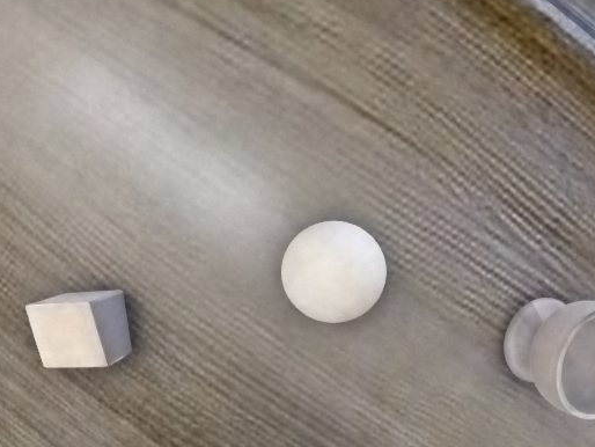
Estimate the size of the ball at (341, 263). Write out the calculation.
True size ~ 4.1 cm
Edge pixels: (297, 308), (370, 235)
Size in pixels = sqrt((370 - 297)**2 + (308 - 235)**2) = 103 px
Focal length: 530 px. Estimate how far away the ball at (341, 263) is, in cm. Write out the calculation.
Depth = focal length * true size / size in pixels = 530 * 4.1 / 103 = 21.1 cm
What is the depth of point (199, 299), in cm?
23.5
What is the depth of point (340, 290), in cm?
19.4
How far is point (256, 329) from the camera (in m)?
0.23
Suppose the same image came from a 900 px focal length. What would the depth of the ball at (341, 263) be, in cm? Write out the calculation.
Depth = focal length * true size / size in pixels = 900 * 4.1 / 103 = 35.8 cm
